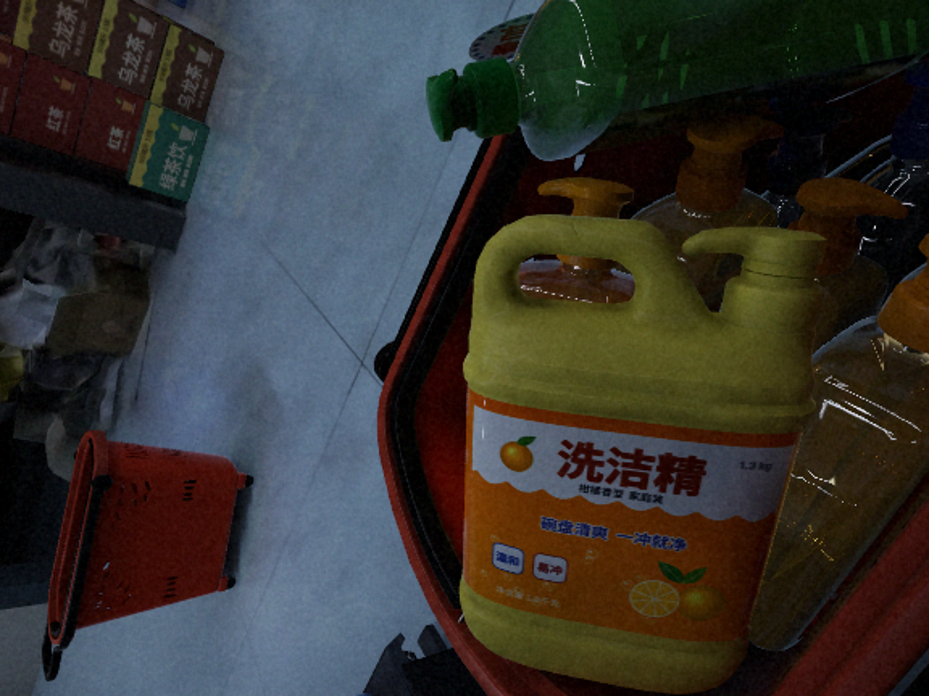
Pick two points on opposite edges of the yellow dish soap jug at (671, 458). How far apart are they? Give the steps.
Physical size ≈ 13.4 cm
Opposite edges: (466, 433), (791, 474)
Size in pixels = √((791 - 466)² + (474 - 433)²) = 328 px
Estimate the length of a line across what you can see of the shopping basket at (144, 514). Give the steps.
Physical size ≈ 45.6 cm
Opposite edges: (56, 552), (233, 586)
Size in pixels = √((233 - 56)² + (586 - 552)²) = 180 px
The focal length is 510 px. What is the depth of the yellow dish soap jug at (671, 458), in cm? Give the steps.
Depth = focal length × physical size / size in pixels = 510 × 13.4 / 328 = 20.8 cm
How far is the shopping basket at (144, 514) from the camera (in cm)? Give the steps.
Depth = focal length × physical size / size in pixels = 510 × 45.6 / 180 = 129.2 cm
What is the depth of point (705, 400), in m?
0.195
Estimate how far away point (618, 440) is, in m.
0.205
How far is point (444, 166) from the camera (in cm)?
102.5
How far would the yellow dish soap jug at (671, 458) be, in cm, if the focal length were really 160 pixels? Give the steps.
Depth = focal length × physical size / size in pixels = 160 × 13.4 / 328 = 6.5 cm
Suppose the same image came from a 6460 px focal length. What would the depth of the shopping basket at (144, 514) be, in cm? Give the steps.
Depth = focal length × physical size / size in pixels = 6460 × 45.6 / 180 = 1636.5 cm
